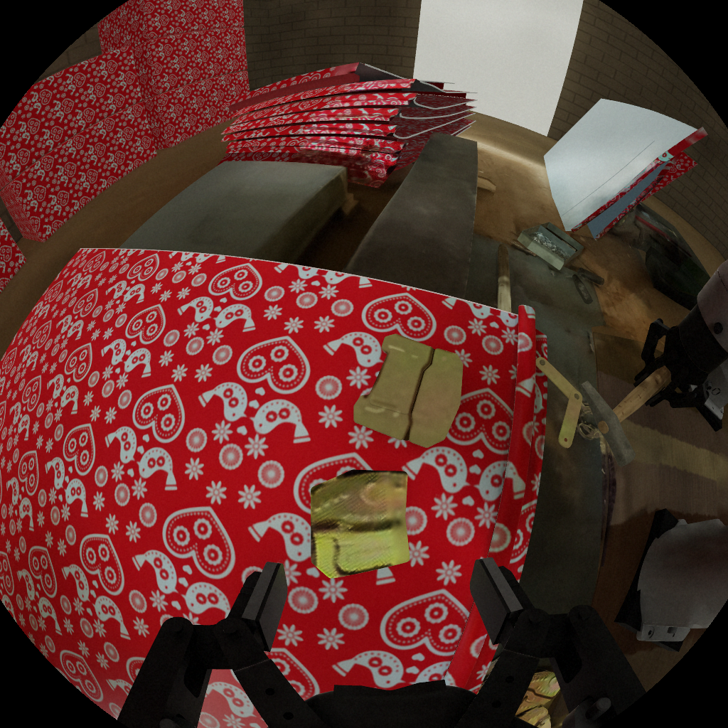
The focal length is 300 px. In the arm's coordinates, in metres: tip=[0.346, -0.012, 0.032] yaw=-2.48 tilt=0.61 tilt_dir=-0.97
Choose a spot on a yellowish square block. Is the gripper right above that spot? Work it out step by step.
Yellowish square block: at (370, 526)
Going straight down, the gripper lands at: (372, 563)
Offset right in the image ≈ -0.002 m
Offset up in the image ≈ 0.023 m
Image right, in the arm's axes = (cos(yaw), sin(yaw)) = (cos(-2.48), sin(-2.48)) = (-0.789, -0.614)
Image up, in the arm's axes = (-sin(yaw), cos(yaw)) = (0.614, -0.789)
Move = offset right · image right + offset up · image up = -0.002 · (-0.789, -0.614) + 0.023 · (0.614, -0.789) = (0.016, -0.017) m
Target = tip + move = (0.346, -0.012) + (0.016, -0.017) = (0.362, -0.029) m
Distance to move = √(0.016² + (-0.017)²) = 0.023 m
Lined up (within 0.02 m)? 0.023 ≥ 0.02, so no
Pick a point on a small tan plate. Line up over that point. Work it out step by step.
Small tan plate: at (424, 417)
Going straight down, the gripper lands at: (372, 563)
Offset right in the image ≈ 0.037 m
Offset up in the image ≈ 0.097 m
Image right, in the arm's axes = (cos(yaw), sin(yaw)) = (cos(-2.48), sin(-2.48)) = (-0.789, -0.614)
Image up, in the arm's axes = (-sin(yaw), cos(yaw)) = (0.614, -0.789)
Move = offset right · image right + offset up · image up = 0.037 · (-0.789, -0.614) + 0.097 · (0.614, -0.789) = (0.030, -0.099) m
Target = tip + move = (0.346, -0.012) + (0.030, -0.099) = (0.376, -0.111) m
Distance to move = √(0.030² + (-0.099)²) = 0.103 m
Lined up to begin with (within 0.02 m)? 0.103 ≥ 0.02, so no
